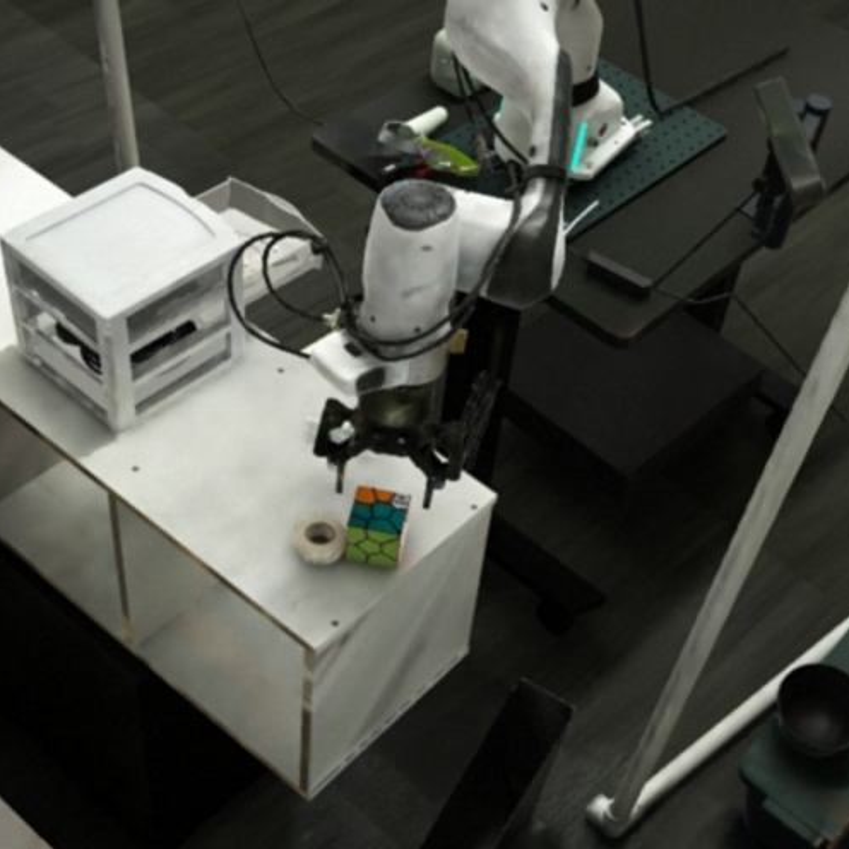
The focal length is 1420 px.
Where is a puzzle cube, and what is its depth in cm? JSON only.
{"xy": [377, 538], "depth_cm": 148.3}
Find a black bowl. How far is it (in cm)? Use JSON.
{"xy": [832, 706], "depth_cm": 222.9}
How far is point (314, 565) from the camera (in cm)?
150.6
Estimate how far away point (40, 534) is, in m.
1.857
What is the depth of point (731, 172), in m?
2.165
